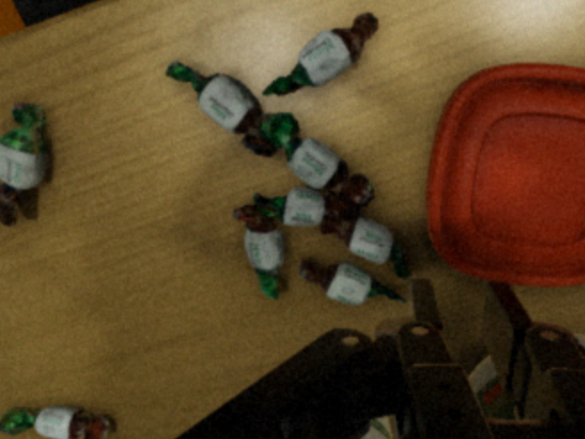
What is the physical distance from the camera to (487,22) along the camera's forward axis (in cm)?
22.0

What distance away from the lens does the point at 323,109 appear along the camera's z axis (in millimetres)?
246

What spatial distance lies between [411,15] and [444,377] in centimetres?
18.9

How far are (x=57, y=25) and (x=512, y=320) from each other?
0.250 m

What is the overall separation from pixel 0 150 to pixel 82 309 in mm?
96

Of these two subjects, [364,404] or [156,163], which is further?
[156,163]

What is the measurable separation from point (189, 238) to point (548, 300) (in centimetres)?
20.7

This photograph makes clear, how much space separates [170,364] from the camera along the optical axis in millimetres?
305

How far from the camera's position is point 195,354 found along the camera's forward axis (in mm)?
299

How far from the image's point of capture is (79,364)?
0.316 metres

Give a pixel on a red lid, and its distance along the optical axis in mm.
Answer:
(546, 134), 221 mm

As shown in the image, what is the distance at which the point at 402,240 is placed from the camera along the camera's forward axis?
0.839 ft

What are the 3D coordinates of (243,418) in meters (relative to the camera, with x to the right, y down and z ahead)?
(-0.008, 0.039, 0.092)

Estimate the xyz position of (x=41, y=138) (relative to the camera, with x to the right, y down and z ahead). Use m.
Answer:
(-0.121, -0.039, 0.274)

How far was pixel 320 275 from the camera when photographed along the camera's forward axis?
0.843 ft

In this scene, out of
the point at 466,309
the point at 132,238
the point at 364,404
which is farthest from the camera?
the point at 132,238

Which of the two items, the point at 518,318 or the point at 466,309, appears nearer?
the point at 518,318

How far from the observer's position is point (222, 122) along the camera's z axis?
0.809 ft
